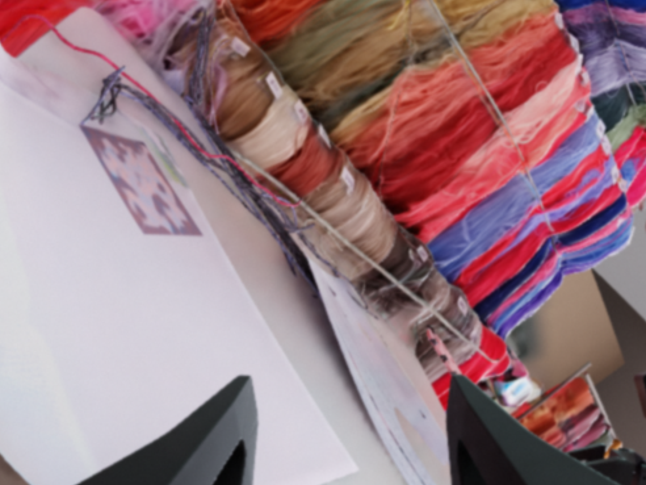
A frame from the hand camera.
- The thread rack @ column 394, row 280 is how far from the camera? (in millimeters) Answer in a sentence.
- The camera sees the thread rack @ column 394, row 280 at a depth of 609 millimetres.
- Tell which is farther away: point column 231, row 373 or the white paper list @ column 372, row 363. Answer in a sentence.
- Of the pair point column 231, row 373 and the white paper list @ column 372, row 363, the one farther out is the white paper list @ column 372, row 363.
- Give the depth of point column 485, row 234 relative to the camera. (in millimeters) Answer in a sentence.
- Looking through the camera, point column 485, row 234 is about 701 millimetres away.
